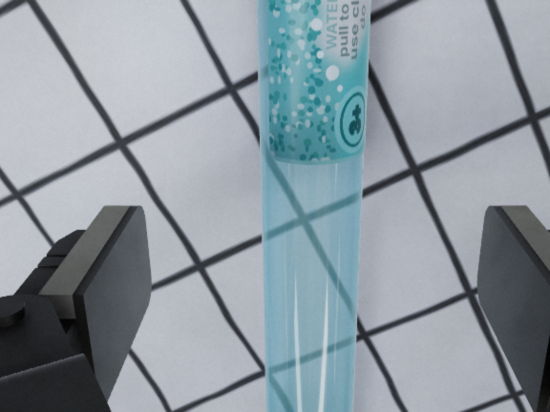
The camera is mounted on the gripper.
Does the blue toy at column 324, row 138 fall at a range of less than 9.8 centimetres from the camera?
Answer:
no
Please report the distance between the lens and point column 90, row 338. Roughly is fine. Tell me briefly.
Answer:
Roughly 10 centimetres from the viewpoint.
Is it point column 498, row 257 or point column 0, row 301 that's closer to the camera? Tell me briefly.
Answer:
Point column 0, row 301, by the look of it.
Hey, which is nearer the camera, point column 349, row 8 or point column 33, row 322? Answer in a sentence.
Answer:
Point column 33, row 322 is nearer the lens.
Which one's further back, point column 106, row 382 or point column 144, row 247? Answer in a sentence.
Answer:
I'd go with point column 144, row 247.
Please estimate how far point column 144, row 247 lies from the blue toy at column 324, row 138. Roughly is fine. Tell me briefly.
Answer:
Around 6 centimetres, point to point.
